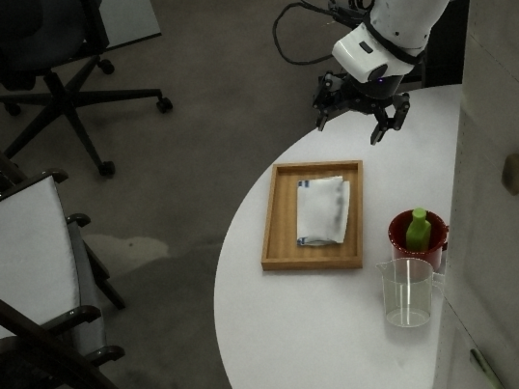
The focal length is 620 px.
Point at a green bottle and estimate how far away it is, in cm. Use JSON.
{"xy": [418, 230], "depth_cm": 95.7}
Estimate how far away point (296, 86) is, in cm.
251.2
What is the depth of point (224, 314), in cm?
102.1
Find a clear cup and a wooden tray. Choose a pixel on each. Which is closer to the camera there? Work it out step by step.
Clear cup: pixel (410, 293), depth ≈ 91.8 cm
Wooden tray: pixel (324, 165), depth ≈ 116.2 cm
Depths: 91.8 < 116.2
Closer: clear cup
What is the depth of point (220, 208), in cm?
217.0
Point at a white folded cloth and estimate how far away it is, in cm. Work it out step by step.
Position in the image: (330, 219)
Edges: (297, 210), (348, 210)
Size in the image = 348 − 297 = 51 px
Real size ≈ 9.3 cm
Depth = focal length × real size / size in the image = 620 × 9.3 / 51 = 113.1 cm
